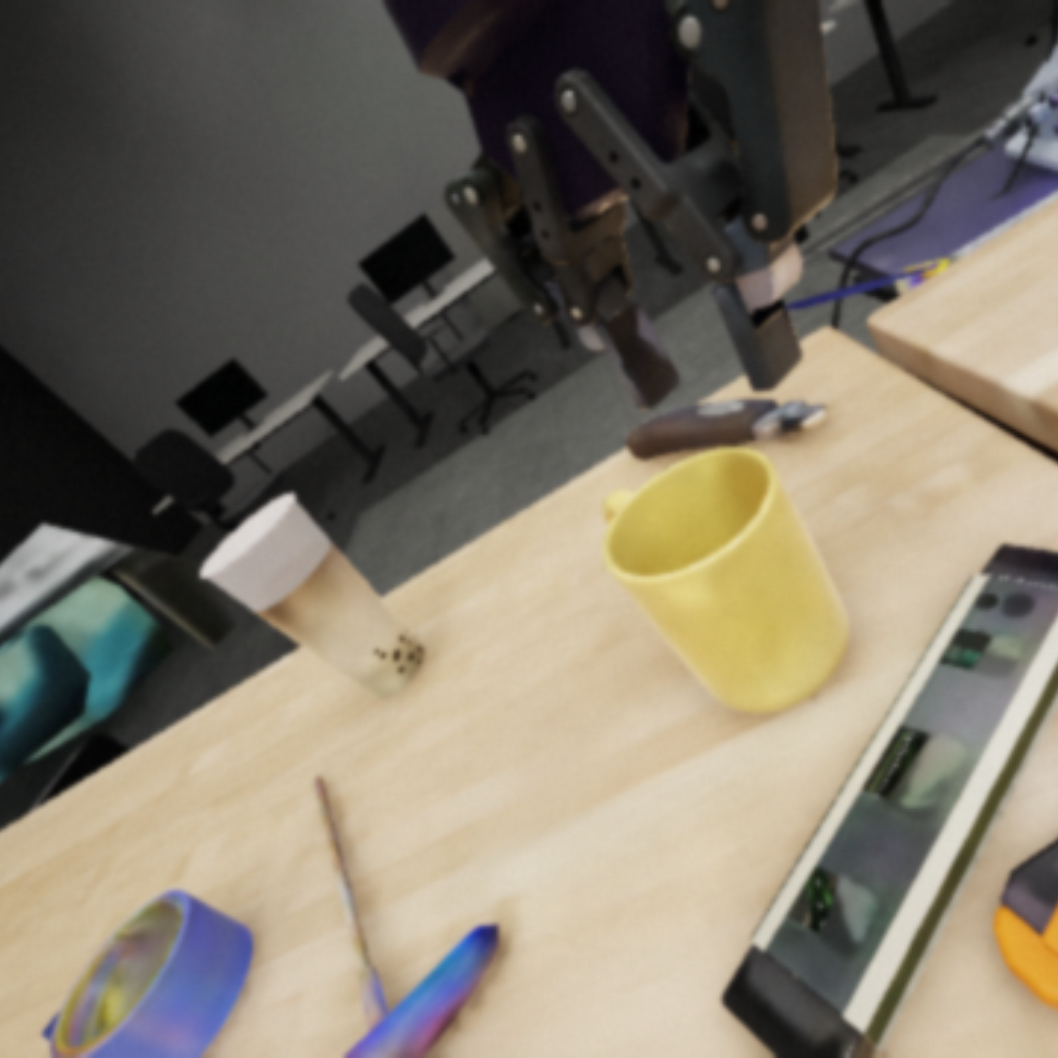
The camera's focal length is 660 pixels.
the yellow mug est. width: 0.080 metres
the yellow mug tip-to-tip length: 0.127 metres
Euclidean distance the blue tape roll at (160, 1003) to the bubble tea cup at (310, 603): 0.232 metres
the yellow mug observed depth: 0.265 metres
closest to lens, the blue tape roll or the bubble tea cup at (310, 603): the blue tape roll
